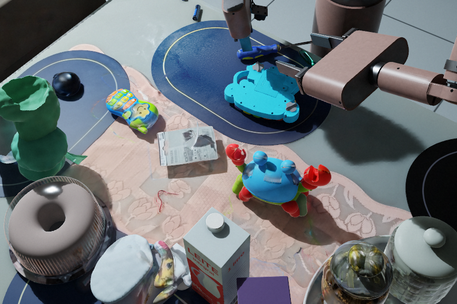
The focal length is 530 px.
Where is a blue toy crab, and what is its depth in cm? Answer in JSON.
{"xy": [273, 183], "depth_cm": 95.2}
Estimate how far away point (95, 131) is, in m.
1.182
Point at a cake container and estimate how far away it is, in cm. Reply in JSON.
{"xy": [46, 214], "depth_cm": 95.1}
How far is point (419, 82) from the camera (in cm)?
69.3
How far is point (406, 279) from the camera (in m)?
0.826
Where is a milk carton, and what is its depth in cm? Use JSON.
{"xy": [213, 250], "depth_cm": 77.7}
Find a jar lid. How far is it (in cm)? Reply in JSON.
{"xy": [447, 253], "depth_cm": 80.1}
